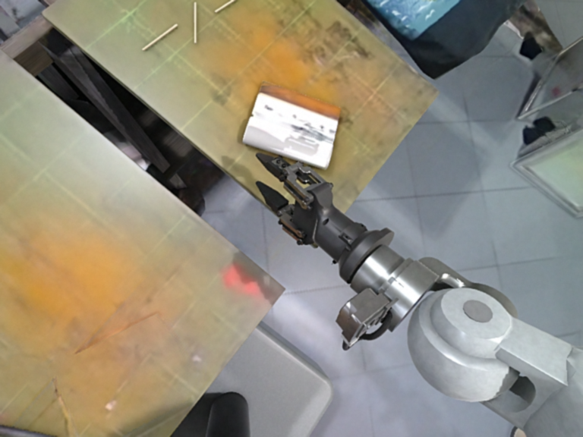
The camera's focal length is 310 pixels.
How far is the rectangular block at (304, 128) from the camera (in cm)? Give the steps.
Actual span: about 14.6 cm
Endpoints: (252, 111), (333, 138)
Apparent span = sqrt((333 - 252)^2 + (138 - 111)^2) = 85 px
Depth = focal length * actual span / apparent span = 310 * 14.6 / 85 = 53.2 cm
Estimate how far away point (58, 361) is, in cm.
42.9
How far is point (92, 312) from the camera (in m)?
0.446
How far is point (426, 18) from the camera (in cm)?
61.9
